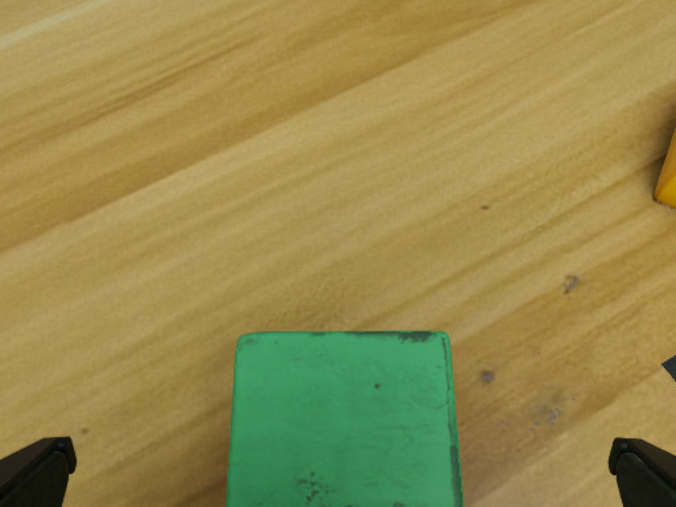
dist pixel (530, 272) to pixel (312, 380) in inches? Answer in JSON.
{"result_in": 4.7}
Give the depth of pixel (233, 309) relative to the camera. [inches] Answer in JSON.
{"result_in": 8.6}
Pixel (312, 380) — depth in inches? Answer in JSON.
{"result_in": 4.9}
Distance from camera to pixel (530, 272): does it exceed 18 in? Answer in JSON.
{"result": false}
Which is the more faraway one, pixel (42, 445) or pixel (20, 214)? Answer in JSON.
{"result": "pixel (20, 214)"}
